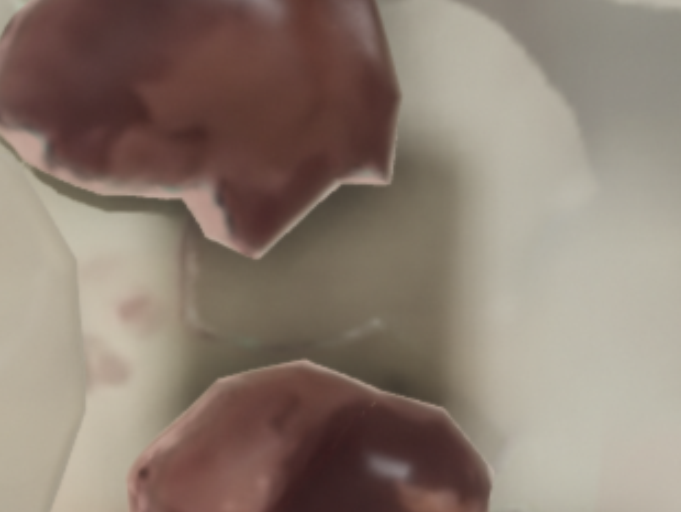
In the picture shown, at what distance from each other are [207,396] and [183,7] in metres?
0.056

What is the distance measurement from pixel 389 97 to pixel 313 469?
54 millimetres

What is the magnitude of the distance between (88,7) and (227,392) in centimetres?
5.6

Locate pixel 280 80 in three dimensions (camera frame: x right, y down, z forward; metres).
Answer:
(-0.008, -0.022, 0.149)

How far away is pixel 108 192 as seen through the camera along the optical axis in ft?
0.533

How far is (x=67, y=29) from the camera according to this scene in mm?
150

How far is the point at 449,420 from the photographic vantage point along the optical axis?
17.0cm

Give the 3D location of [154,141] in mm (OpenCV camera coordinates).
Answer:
(-24, -15, 153)

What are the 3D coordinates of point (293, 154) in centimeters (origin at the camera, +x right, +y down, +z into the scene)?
(-0.6, -1.3, 15.3)

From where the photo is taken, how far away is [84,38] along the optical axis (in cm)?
14.9

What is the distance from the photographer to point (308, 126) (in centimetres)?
15.1

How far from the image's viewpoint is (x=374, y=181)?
0.528 feet

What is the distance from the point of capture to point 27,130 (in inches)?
6.05

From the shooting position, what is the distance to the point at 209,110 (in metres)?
0.150

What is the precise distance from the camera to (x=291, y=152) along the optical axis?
153 millimetres

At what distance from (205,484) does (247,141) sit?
49 mm
